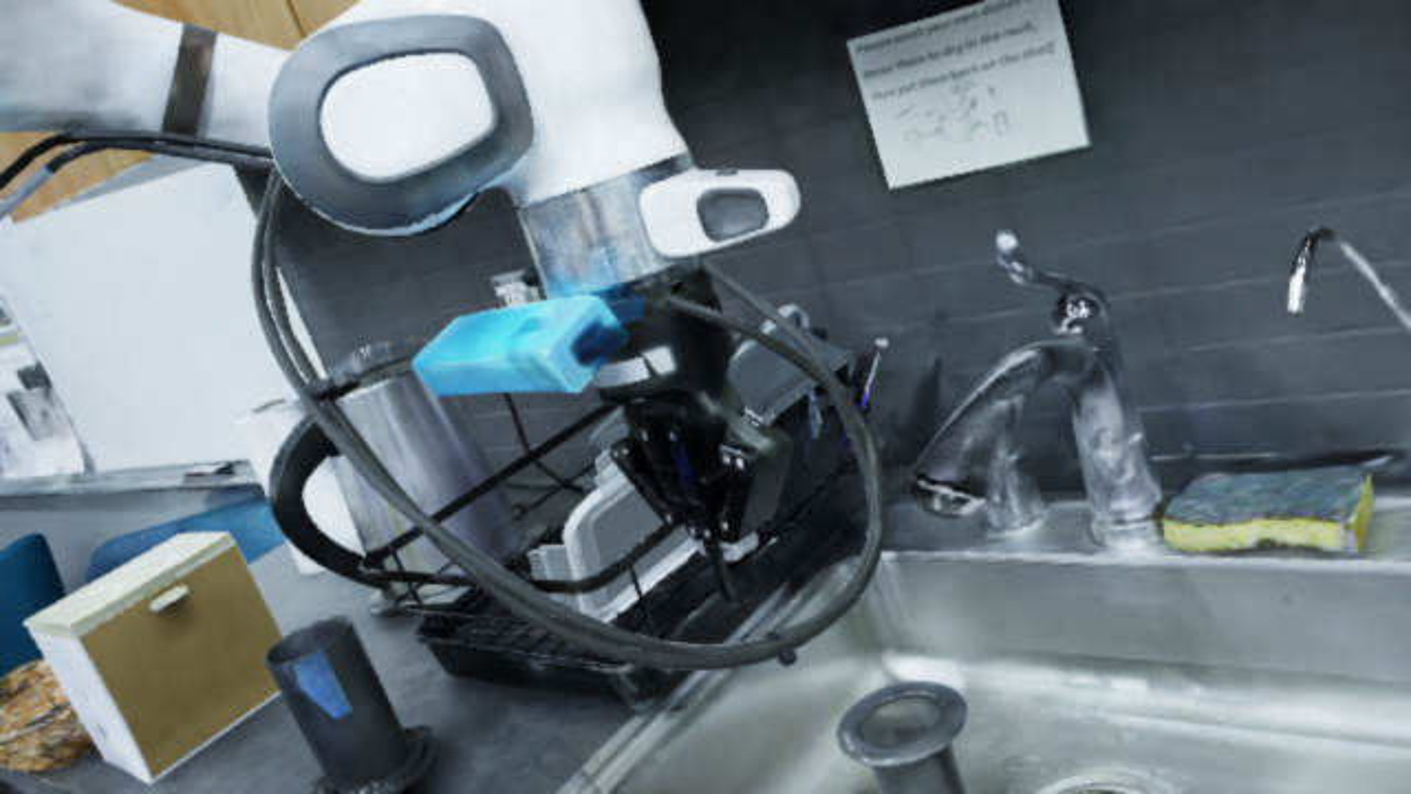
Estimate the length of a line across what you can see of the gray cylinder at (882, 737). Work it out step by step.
Physical size ≈ 7.6 cm
Edges: (836, 737), (954, 737)
Size in pixels = 954 - 836 = 118 px
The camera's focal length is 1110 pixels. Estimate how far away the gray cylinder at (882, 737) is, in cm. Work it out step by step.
Distance = focal length * physical size / size in pixels = 1110 * 7.6 / 118 = 71.5 cm
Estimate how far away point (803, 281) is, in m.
1.056
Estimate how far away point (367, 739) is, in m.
0.795
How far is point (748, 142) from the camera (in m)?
1.026
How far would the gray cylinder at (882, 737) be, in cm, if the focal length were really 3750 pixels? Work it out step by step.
Distance = focal length * physical size / size in pixels = 3750 * 7.6 / 118 = 241.5 cm
